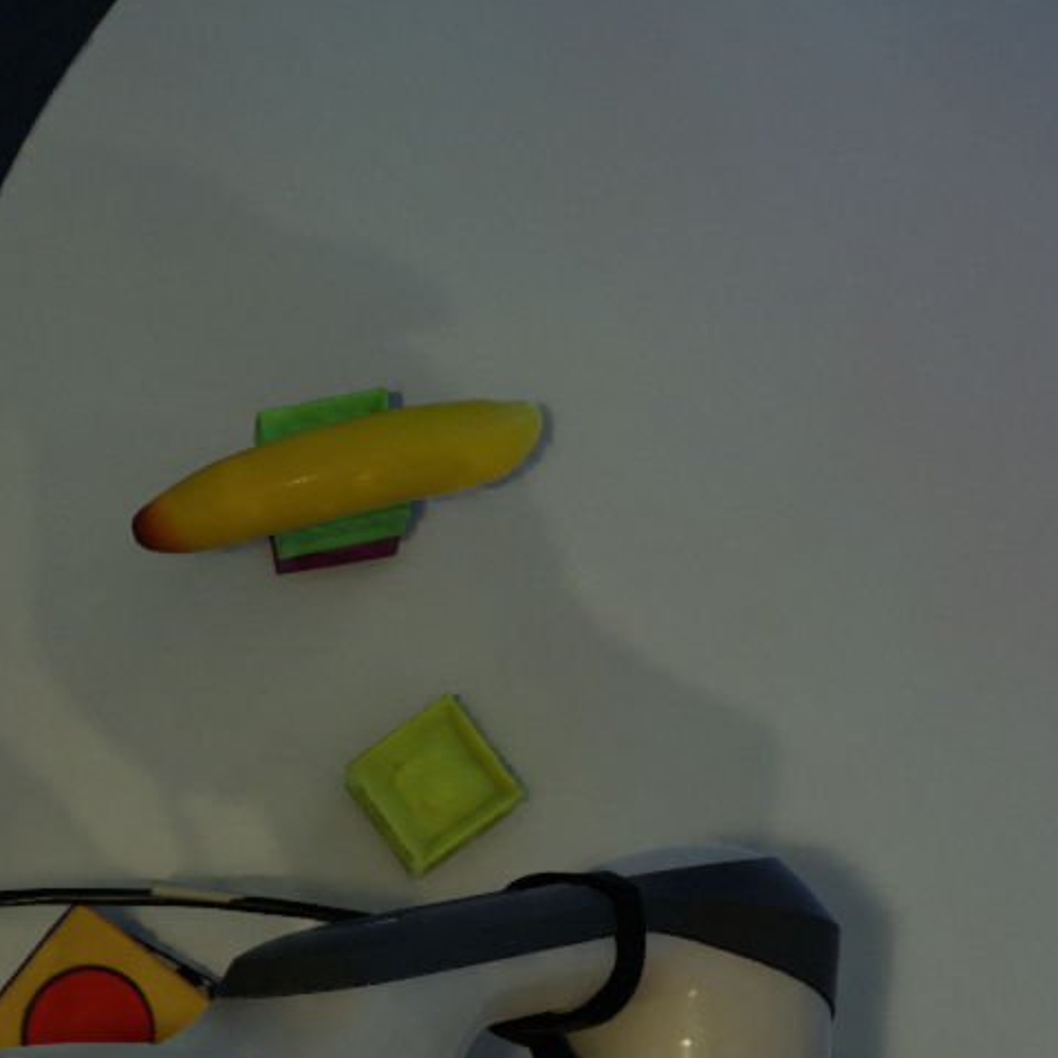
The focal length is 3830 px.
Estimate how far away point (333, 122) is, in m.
1.709
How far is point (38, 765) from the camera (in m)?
1.652
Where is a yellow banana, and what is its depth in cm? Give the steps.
Location: (307, 492)
Edge pixels: (132, 519), (542, 421)
Span in the image = √((542 − 132)² + (519 − 421)²) = 422 px
Actual span ≈ 17.3 cm
Depth = focal length × actual span ÷ span in the image = 3830 × 17.3 ÷ 422 = 157.0 cm
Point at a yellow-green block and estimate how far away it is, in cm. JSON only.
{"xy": [422, 763], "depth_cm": 161.7}
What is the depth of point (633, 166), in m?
1.720
